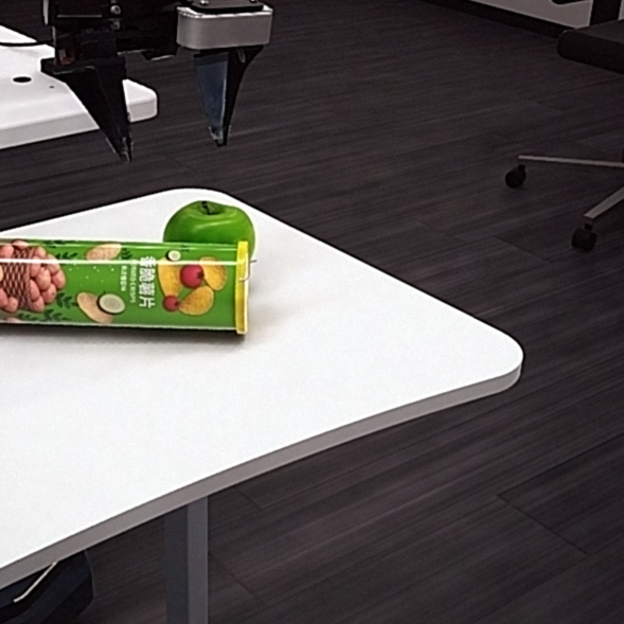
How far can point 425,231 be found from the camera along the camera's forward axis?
112.40 inches

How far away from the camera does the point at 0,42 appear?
4.340 ft

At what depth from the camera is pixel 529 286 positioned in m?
2.594

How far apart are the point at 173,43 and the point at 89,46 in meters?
0.078

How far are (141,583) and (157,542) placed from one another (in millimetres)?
95

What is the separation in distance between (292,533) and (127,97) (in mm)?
804

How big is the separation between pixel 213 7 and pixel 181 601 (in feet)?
1.843

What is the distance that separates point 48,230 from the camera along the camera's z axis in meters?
1.079

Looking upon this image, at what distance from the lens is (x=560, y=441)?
2019mm

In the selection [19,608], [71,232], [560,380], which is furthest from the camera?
[560,380]

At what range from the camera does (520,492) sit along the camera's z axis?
187.3cm

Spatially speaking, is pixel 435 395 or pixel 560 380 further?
pixel 560 380

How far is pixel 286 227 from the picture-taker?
111.3 centimetres

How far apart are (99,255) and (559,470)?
125.2 centimetres

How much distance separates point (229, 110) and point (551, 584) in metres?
1.023

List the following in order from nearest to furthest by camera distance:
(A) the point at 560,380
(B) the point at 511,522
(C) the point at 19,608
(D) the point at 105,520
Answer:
(D) the point at 105,520 → (C) the point at 19,608 → (B) the point at 511,522 → (A) the point at 560,380

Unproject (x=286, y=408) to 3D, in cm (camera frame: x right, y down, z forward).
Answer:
(-1.8, 6.9, 81.2)

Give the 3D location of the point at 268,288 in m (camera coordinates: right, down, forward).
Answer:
(-0.038, -0.020, 0.988)

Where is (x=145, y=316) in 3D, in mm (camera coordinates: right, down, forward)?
(-129, 3, 880)

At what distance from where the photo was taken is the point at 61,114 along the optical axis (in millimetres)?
1142

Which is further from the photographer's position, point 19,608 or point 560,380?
point 560,380

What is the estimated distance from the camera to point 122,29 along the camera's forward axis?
2.826 ft
